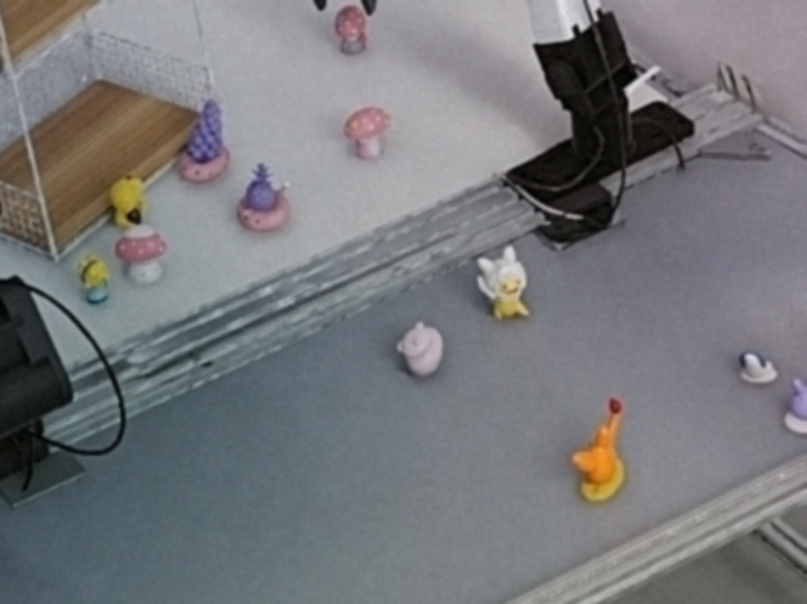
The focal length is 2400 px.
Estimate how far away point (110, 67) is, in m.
2.953
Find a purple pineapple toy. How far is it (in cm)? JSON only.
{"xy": [271, 215], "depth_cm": 262.5}
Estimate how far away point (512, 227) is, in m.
2.549
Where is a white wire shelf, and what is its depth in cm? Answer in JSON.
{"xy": [81, 133], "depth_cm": 282.3}
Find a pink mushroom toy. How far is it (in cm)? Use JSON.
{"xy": [371, 123], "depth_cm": 267.9}
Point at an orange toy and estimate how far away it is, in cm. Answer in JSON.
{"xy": [601, 461], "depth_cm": 221.9}
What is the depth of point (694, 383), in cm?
233.5
